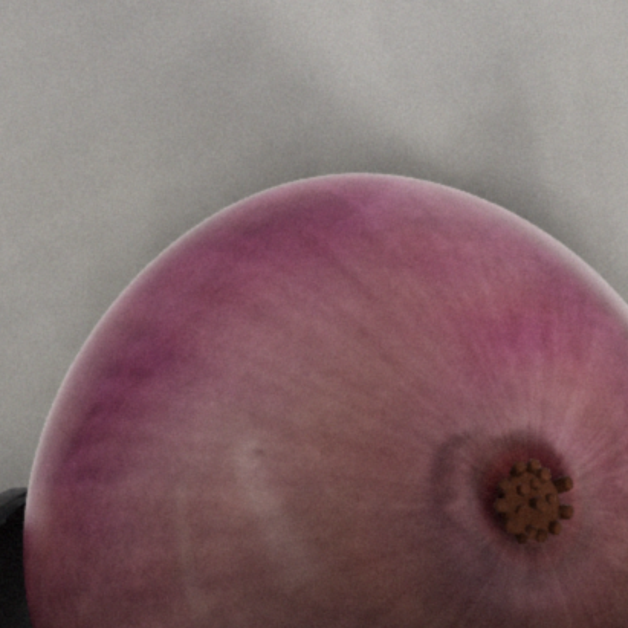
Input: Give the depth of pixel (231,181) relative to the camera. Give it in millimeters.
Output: 169mm
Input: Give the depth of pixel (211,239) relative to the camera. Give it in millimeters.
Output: 121mm
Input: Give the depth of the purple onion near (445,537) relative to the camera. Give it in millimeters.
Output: 104mm
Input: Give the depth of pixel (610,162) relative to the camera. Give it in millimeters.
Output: 163mm
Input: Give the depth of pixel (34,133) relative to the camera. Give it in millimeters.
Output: 171mm
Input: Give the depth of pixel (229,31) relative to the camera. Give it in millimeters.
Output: 167mm
